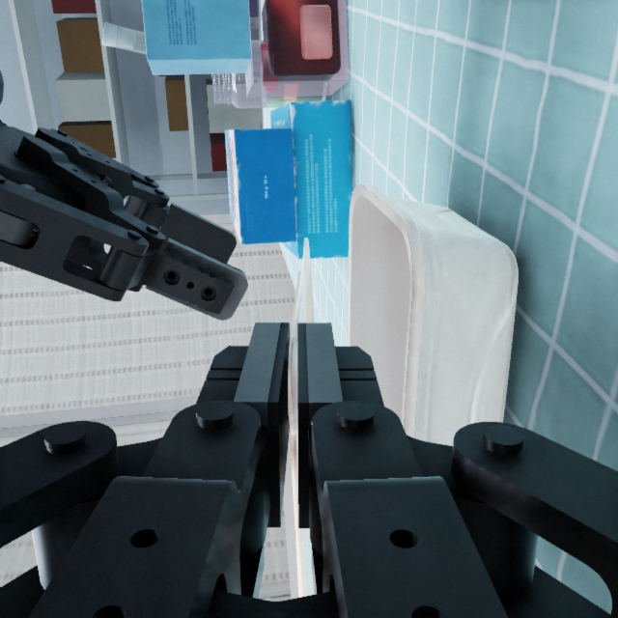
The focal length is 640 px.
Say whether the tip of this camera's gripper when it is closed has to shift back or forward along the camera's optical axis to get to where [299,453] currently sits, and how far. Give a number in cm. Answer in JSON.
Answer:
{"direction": "back", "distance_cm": 2.9}

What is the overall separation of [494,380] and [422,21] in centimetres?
20.9

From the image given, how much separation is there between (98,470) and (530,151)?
0.743ft

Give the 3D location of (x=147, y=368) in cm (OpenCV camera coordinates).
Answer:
(-35.3, 13.0, 140.3)

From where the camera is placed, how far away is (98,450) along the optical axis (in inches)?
3.14

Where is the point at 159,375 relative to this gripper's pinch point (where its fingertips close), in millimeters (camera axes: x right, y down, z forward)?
(-321, 130, 1271)

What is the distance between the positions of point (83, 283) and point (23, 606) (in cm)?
16.0

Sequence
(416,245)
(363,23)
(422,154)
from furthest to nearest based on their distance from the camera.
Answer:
1. (363,23)
2. (422,154)
3. (416,245)

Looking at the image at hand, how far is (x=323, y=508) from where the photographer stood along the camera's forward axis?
0.069 meters

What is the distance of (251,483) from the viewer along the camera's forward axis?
80 mm

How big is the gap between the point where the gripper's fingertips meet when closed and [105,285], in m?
0.130

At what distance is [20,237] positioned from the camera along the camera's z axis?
8.50 inches

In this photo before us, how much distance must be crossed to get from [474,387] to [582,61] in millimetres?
134

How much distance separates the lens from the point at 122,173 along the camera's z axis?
0.297 m

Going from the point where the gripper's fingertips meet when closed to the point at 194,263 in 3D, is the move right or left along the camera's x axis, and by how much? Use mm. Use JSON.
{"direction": "left", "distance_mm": 43}

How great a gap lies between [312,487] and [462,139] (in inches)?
10.47

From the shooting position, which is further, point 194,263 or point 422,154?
point 422,154

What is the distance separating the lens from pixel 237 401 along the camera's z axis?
94mm

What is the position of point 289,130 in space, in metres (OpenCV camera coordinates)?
(-0.016, -0.148, 0.532)

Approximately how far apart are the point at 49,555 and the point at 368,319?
11.51 inches

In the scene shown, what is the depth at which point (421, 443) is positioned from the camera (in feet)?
0.297

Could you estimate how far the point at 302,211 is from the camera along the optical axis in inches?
21.86

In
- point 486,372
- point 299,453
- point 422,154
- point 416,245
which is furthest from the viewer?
point 422,154

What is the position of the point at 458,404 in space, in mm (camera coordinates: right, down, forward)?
(64, 41, 277)

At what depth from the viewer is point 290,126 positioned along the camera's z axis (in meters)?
0.543

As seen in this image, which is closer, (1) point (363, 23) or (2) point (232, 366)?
(2) point (232, 366)

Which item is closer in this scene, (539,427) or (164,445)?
(164,445)
